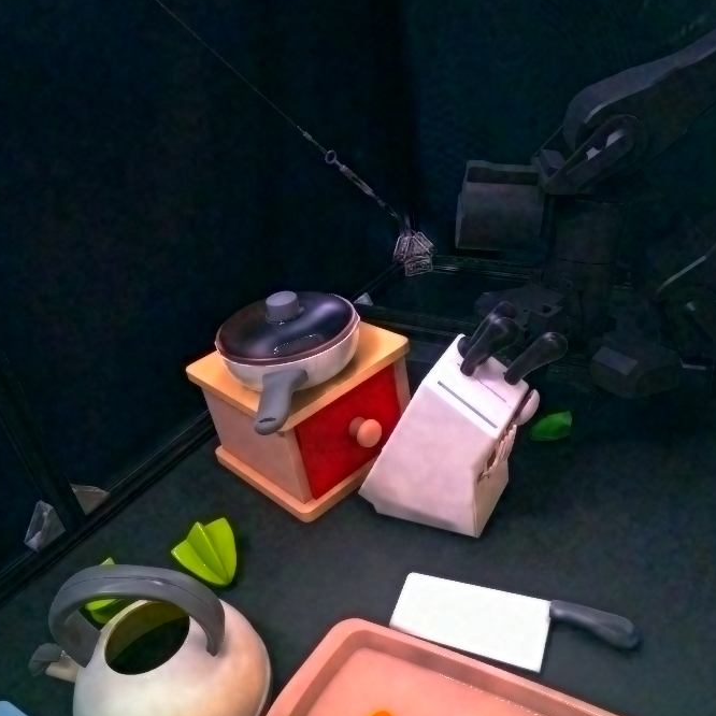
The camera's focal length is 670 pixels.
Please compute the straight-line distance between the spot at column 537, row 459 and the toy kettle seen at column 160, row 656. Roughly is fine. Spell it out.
thirty-four centimetres
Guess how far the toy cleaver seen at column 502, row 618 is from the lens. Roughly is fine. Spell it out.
forty-five centimetres
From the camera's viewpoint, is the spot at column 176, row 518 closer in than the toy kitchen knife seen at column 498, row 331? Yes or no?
no
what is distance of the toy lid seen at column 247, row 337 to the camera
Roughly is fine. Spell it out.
fifty-four centimetres
